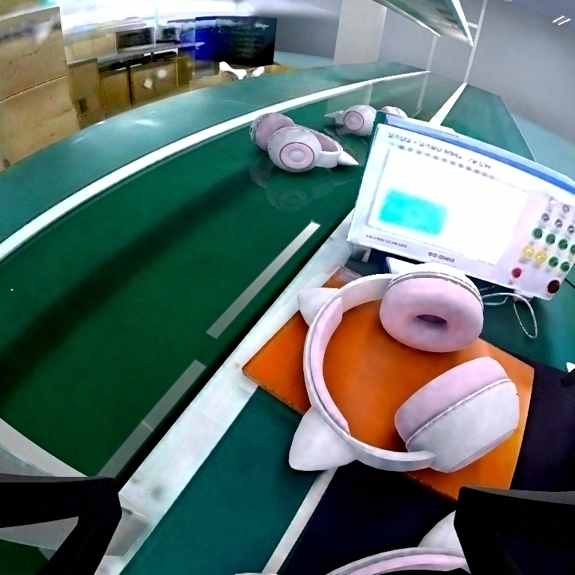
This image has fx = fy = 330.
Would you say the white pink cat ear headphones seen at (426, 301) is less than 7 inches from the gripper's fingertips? No.
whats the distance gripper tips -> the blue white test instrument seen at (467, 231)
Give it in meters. 0.349 meters.
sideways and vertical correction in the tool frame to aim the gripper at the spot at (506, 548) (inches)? 6.9 inches to the right / 6.0 inches down.
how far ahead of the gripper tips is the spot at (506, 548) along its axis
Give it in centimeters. 12.2 centimeters.
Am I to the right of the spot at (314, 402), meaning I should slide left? No.
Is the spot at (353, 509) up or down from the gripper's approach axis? Down.
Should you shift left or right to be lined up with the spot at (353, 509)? Right.
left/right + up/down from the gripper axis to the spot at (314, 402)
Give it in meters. 0.012 meters to the right / 0.011 meters down.
